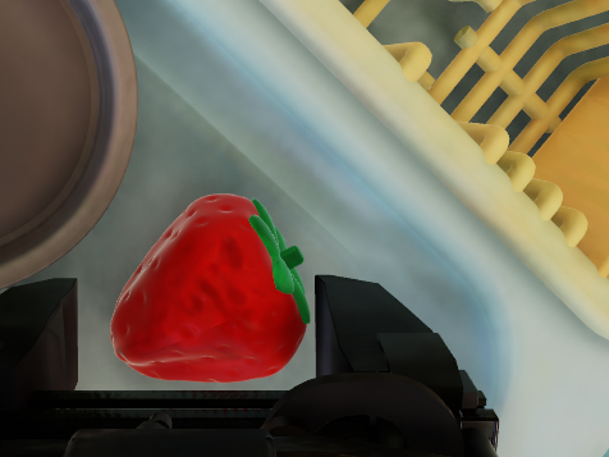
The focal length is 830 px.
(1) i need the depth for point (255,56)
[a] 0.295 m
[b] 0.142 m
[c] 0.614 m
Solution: b
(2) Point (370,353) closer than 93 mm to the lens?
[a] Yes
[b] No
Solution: b
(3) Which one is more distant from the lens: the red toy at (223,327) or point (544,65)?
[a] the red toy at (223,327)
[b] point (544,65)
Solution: b
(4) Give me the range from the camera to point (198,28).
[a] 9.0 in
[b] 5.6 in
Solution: b
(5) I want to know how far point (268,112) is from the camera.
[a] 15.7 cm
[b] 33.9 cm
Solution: a
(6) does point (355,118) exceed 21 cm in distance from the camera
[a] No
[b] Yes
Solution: a
